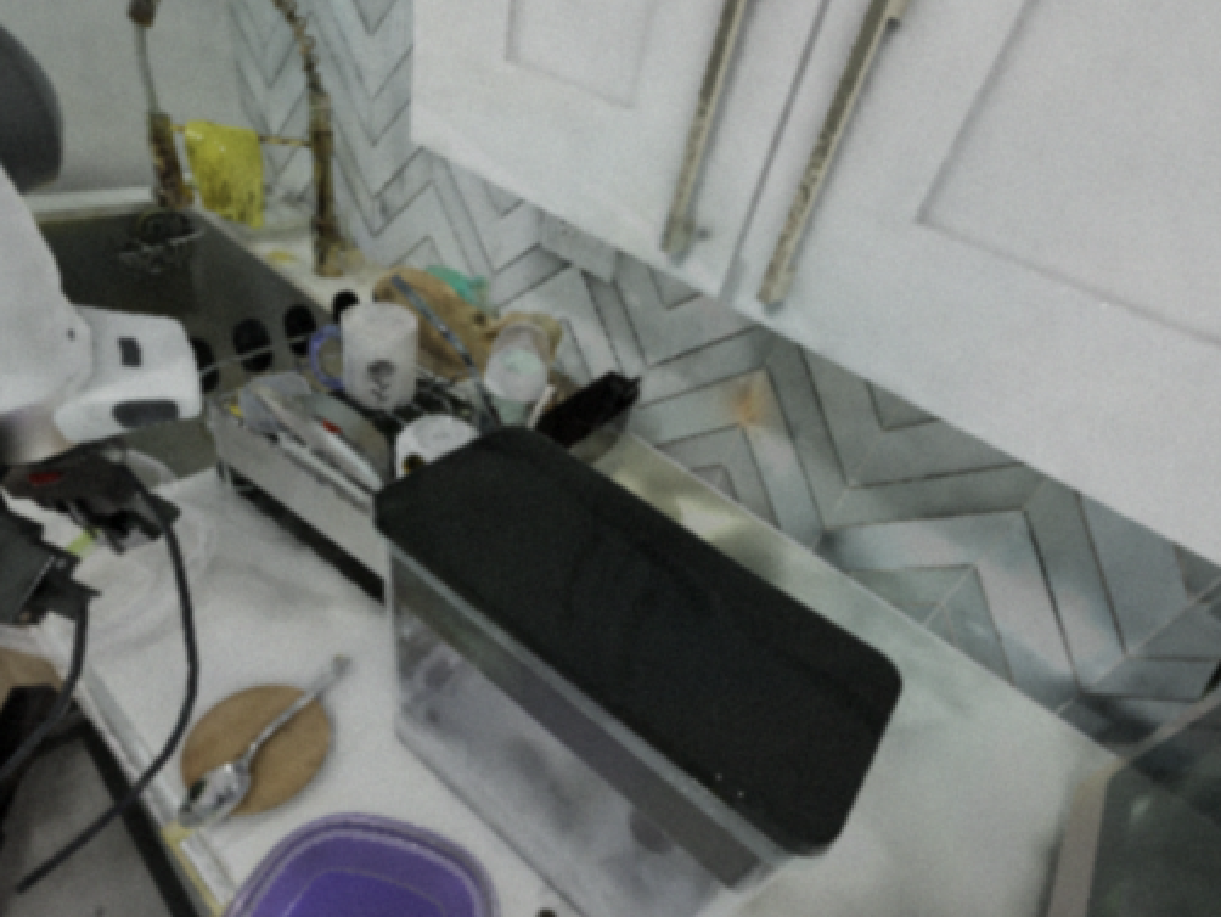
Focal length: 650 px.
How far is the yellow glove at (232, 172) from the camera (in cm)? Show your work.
Real size: about 9.6 cm
Endpoints: (192, 175), (262, 171)
Size in the image = sqrt((262 - 192)^2 + (175 - 171)^2) = 70 px
Distance = focal length * real size / size in the image = 650 * 9.6 / 70 = 89.1 cm
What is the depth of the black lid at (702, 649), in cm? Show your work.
Real size: about 28.7 cm
Endpoints: (450, 451), (865, 777)
Size in the image = sqrt((865 - 450)^2 + (777 - 451)^2) = 528 px
Distance = focal length * real size / size in the image = 650 * 28.7 / 528 = 35.3 cm
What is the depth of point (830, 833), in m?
0.274
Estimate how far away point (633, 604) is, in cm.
34.8
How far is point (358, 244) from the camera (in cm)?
117.0
